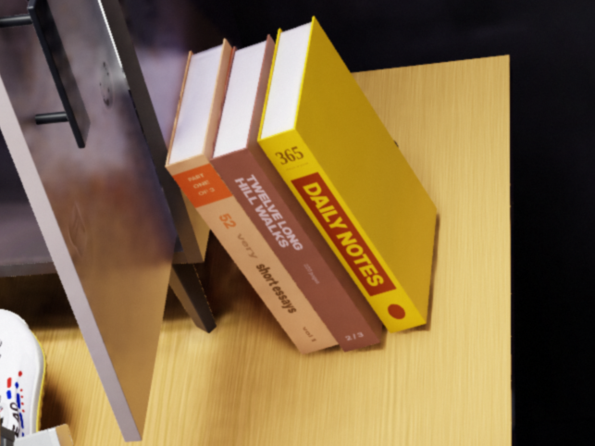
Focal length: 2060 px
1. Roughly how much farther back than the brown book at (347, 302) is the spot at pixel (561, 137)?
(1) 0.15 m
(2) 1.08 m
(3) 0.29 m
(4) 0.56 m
4
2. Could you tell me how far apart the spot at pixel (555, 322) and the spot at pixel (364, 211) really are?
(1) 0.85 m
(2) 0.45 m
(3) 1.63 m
1
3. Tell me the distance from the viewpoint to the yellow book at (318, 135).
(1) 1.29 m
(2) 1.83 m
2
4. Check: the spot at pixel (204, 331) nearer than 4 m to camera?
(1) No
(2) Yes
2
